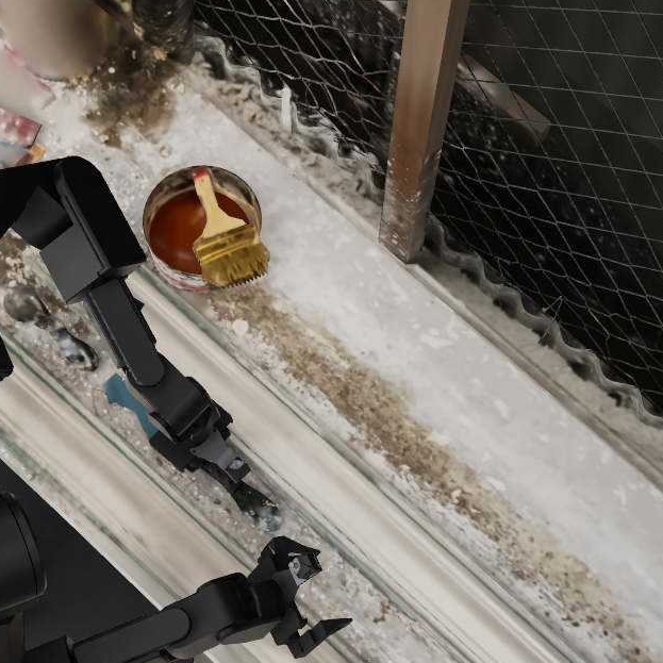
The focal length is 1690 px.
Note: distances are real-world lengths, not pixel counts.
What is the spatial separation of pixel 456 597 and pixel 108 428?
541mm

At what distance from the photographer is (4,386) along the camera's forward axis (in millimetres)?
2393

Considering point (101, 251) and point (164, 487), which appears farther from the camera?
point (164, 487)

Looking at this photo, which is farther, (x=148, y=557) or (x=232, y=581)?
(x=148, y=557)

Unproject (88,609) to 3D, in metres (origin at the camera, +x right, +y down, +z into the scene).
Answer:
(-0.411, 0.471, 2.867)

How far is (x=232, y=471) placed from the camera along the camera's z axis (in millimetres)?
2237

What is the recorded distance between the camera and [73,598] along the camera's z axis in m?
2.872

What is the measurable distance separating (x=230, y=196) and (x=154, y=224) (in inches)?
4.63

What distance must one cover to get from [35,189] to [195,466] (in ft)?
1.409

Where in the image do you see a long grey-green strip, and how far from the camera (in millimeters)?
(501, 593), 2324 millimeters

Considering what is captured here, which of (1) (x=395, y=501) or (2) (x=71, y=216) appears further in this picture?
(1) (x=395, y=501)

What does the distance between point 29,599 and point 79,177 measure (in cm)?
61.1

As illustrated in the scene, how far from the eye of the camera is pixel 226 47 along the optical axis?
2.643 metres

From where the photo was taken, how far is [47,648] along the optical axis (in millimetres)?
2091

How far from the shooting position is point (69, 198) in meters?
2.174

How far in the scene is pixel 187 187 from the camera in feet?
8.123

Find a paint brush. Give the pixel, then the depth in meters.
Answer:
(219,260), 2.389 meters

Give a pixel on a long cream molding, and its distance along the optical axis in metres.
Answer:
(61, 442), 2.369 metres

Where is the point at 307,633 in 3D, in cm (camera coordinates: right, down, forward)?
(-3.1, 38.5, 215.5)

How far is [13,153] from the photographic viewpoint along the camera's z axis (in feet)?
8.260
